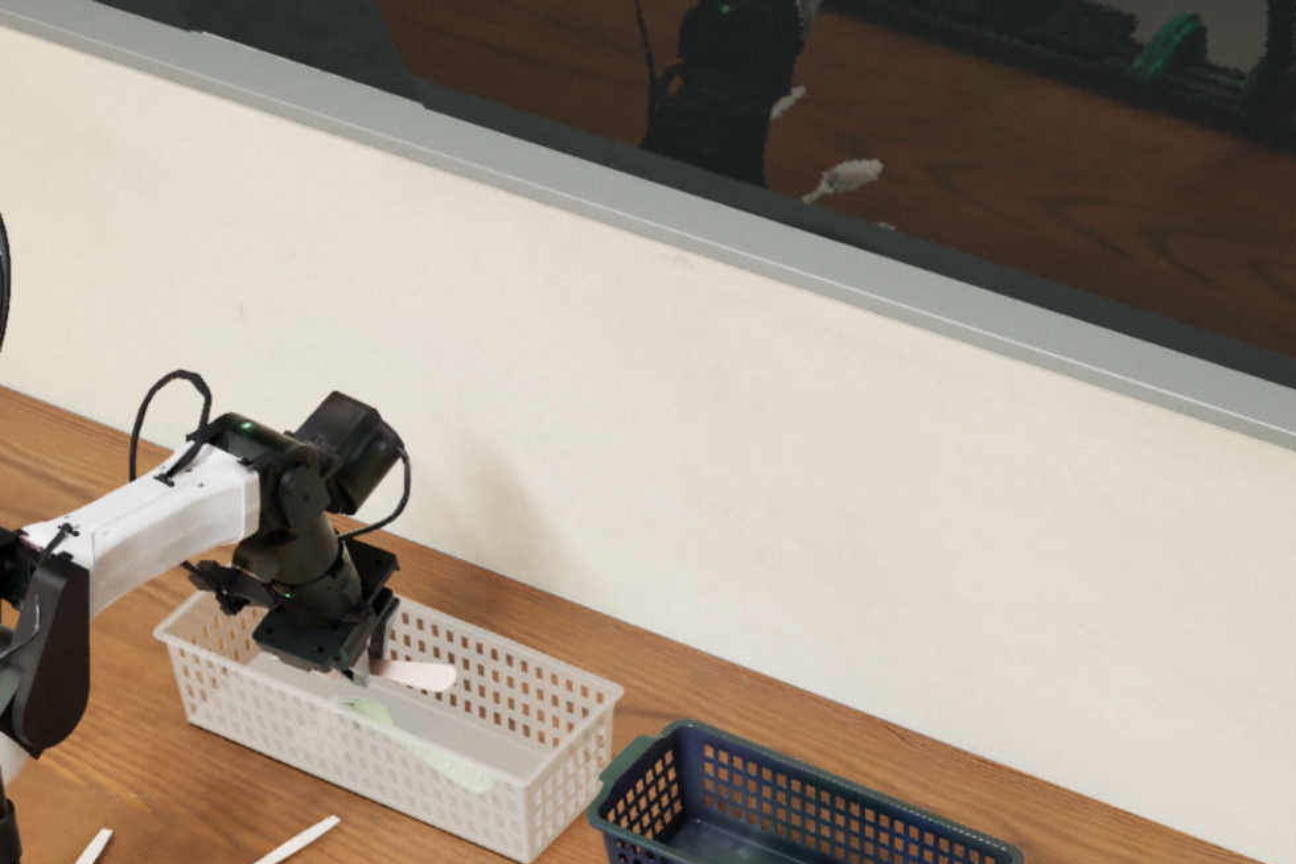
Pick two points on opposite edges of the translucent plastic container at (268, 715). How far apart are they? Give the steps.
Actual size ≈ 14.7 cm
Edge pixels: (344, 789), (421, 604)
Apparent size = √((421 - 344)² + (789 - 604)²) = 200 px
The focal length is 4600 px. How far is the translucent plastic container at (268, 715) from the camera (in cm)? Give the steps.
Distance from the camera = focal length · actual size / apparent size = 4600 · 14.7 / 200 = 338.1 cm
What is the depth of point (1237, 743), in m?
3.215
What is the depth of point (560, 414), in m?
3.390
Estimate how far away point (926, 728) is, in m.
3.381
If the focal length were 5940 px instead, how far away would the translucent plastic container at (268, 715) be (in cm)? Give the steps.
Distance from the camera = focal length · actual size / apparent size = 5940 · 14.7 / 200 = 436.6 cm
